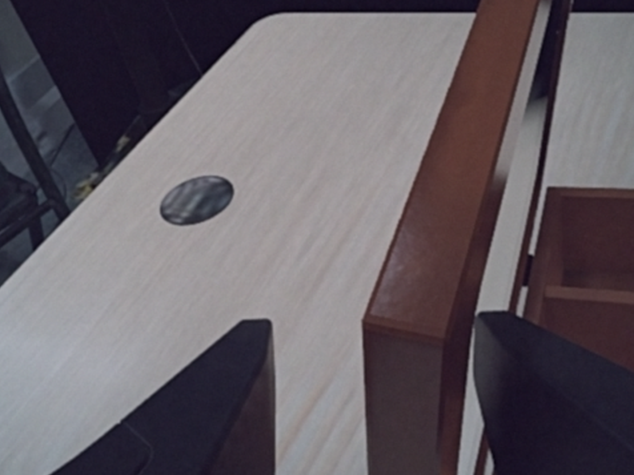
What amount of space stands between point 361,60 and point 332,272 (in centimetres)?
23.0

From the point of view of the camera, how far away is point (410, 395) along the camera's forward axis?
76 mm

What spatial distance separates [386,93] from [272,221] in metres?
0.144

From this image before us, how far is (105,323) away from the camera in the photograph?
447mm

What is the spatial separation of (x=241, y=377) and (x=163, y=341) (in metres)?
0.354

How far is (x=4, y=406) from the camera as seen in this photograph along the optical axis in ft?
1.365

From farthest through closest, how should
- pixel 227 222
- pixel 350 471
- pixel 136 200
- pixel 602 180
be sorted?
pixel 136 200 → pixel 227 222 → pixel 602 180 → pixel 350 471

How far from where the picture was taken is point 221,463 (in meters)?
0.069

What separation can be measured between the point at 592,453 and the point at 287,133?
0.493 meters

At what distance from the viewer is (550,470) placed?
0.270 ft

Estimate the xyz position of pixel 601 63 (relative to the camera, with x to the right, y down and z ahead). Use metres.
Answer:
(0.187, -0.115, 0.536)

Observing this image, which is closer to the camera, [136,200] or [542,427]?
[542,427]

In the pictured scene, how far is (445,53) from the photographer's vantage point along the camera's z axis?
59.0 cm

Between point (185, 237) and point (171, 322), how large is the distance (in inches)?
2.81

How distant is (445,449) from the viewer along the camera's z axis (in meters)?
0.086

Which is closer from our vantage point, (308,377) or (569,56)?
(308,377)

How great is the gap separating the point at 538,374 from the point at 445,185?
0.84 inches

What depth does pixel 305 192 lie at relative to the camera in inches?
19.67

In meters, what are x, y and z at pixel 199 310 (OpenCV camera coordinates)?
(-0.064, 0.040, 0.439)

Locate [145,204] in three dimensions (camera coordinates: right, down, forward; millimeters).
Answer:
(-113, -22, 528)

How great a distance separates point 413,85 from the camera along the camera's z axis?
56.6cm

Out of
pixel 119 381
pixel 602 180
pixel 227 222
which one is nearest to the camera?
pixel 119 381

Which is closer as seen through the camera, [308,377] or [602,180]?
[308,377]
